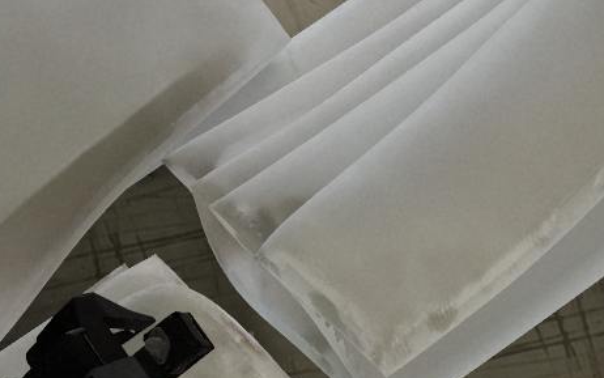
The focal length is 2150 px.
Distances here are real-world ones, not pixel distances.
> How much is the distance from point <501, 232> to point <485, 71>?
0.11 metres.
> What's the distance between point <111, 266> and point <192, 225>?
0.07 metres.
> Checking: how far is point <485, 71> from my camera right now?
1.36 metres.
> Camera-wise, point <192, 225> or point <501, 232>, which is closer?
Point <501, 232>.
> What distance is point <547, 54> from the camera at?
1.37 metres.
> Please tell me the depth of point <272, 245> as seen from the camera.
1.32 metres.
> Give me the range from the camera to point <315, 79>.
1.48 metres.
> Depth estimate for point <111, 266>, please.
1.56 metres.
